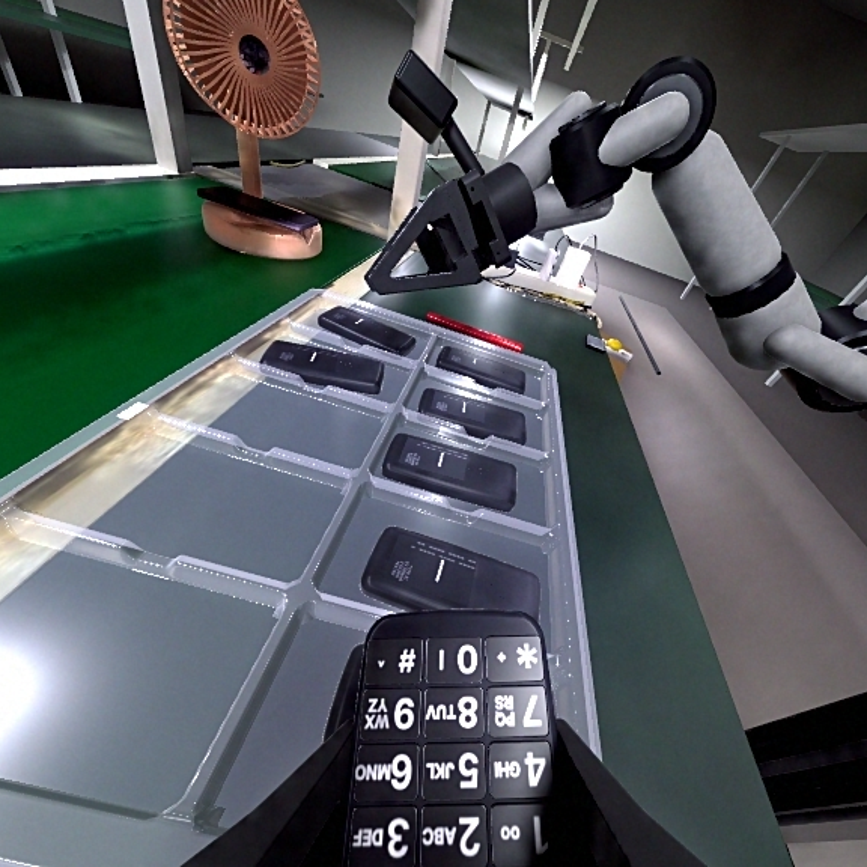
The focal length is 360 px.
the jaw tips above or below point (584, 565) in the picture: below
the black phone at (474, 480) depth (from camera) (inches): 11.2
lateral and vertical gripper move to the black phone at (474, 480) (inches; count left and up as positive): (-0.3, +0.9)
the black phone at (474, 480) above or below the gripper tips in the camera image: above
